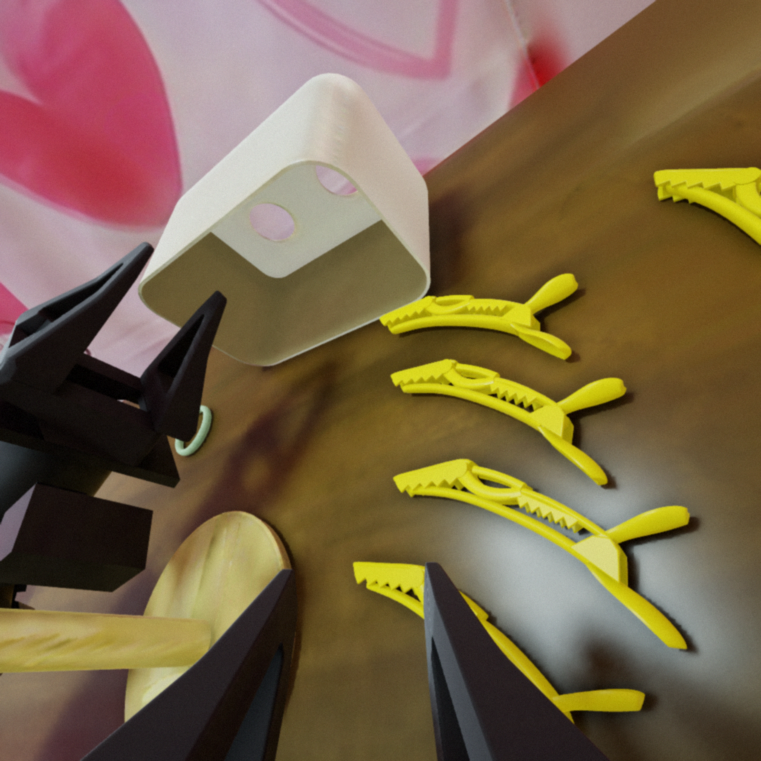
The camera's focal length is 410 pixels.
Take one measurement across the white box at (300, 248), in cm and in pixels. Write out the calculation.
Actual span ≈ 13.2 cm
Endpoints: (220, 161), (369, 323)
Span in pixels = √((369 − 220)² + (323 − 161)²) = 220 px
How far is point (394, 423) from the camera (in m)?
0.22
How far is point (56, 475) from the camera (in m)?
0.20
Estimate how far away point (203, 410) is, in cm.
34.3
